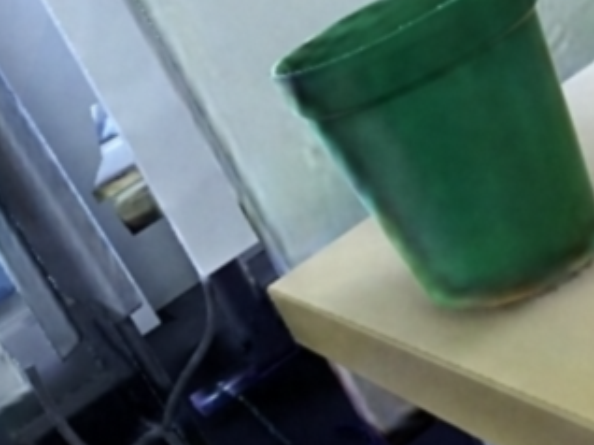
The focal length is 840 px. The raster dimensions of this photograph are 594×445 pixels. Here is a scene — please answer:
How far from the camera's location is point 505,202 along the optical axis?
23.7 centimetres

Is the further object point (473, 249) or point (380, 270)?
point (380, 270)

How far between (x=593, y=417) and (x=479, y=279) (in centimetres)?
6.1

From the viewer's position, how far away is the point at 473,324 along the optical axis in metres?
0.25

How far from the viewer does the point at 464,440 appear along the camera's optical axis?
1.49 metres

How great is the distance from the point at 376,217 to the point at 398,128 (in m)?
0.04

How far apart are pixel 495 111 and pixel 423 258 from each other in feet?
0.16

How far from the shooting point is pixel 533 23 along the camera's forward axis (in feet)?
0.77

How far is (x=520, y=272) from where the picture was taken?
0.25 metres

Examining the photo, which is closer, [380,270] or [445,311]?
[445,311]

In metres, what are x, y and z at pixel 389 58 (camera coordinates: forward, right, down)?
(0.218, 0.023, -0.042)

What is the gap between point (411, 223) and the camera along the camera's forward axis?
0.25 m

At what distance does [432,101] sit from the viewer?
224mm

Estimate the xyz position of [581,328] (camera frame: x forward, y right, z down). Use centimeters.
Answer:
(22.6, 6.9, 2.5)

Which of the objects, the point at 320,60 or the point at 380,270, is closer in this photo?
the point at 320,60

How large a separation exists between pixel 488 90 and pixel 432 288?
6.5 cm

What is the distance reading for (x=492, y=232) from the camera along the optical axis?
0.24 m
